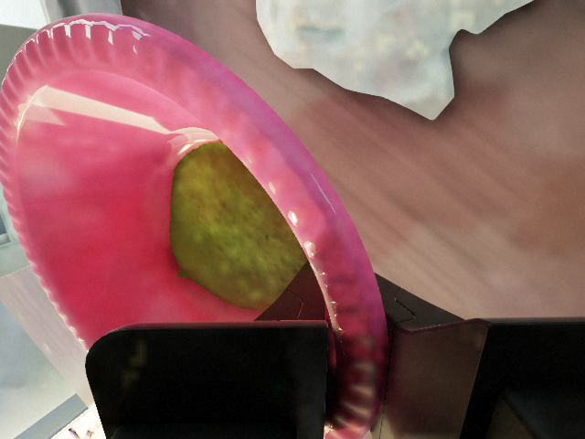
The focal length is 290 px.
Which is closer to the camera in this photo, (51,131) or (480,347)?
(480,347)

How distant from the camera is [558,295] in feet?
0.410

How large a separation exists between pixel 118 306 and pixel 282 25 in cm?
15.3

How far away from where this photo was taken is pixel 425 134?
13.0 cm

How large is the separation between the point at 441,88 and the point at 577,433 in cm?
11.7

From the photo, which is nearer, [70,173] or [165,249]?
[70,173]

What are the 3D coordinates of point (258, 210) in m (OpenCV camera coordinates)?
(-0.012, -0.003, 0.107)

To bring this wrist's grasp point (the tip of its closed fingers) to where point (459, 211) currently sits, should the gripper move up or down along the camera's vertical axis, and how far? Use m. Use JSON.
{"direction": "up", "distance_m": 0.022}

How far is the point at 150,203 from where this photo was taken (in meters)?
0.140

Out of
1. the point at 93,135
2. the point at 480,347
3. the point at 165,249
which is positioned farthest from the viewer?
the point at 165,249

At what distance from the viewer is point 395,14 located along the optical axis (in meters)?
0.112

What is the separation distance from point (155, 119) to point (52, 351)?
478mm

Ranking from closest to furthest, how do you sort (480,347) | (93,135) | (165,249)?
(480,347)
(93,135)
(165,249)

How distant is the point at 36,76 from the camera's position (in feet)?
0.239

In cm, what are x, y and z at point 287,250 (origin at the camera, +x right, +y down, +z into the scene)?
(-0.2, 1.1, 10.9)

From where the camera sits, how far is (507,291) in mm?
133

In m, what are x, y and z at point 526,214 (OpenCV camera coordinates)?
(0.097, -0.002, 0.122)

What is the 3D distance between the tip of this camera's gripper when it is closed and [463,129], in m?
0.084

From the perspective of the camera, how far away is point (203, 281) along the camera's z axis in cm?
14.5

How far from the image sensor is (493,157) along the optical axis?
0.399 feet

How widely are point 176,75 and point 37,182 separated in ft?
0.299

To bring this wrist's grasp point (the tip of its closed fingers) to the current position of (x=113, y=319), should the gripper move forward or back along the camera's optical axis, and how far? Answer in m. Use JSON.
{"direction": "forward", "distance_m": 0.026}

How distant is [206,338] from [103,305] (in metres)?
0.129

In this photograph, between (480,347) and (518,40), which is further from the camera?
(518,40)

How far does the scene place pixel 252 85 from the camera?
0.160 meters

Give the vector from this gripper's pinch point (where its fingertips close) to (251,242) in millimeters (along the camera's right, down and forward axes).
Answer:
(-27, -9, 4)

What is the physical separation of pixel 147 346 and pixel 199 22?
0.183m
